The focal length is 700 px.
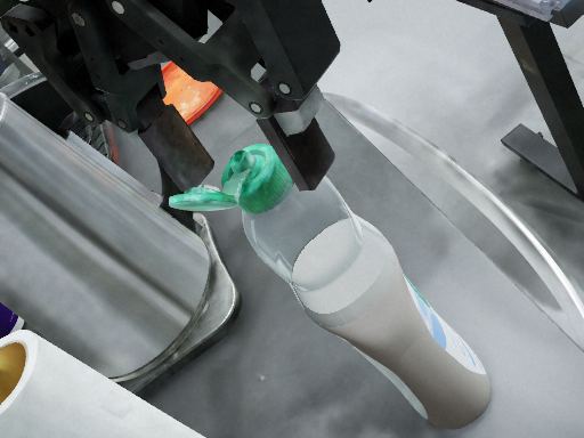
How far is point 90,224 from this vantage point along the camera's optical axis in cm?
51.7

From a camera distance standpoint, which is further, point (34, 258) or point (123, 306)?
point (123, 306)

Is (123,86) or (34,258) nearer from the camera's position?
(123,86)

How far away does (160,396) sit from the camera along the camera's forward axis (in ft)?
1.900

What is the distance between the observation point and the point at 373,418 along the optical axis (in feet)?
1.496

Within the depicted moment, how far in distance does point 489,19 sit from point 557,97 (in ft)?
3.052

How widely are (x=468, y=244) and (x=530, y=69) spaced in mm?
773

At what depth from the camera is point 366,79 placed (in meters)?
2.191

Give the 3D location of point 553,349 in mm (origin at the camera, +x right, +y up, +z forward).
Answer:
(157, -78, 416)

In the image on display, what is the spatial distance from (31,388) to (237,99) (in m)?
0.183

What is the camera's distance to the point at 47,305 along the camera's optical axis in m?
0.526

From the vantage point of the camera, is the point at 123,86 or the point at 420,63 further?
the point at 420,63

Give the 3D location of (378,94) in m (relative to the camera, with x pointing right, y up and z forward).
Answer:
(0.262, 0.380, 2.114)

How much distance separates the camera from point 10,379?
37.0cm

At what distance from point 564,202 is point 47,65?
1412 millimetres

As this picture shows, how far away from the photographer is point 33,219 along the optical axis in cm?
48.9

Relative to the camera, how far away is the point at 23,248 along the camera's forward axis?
1.617 feet
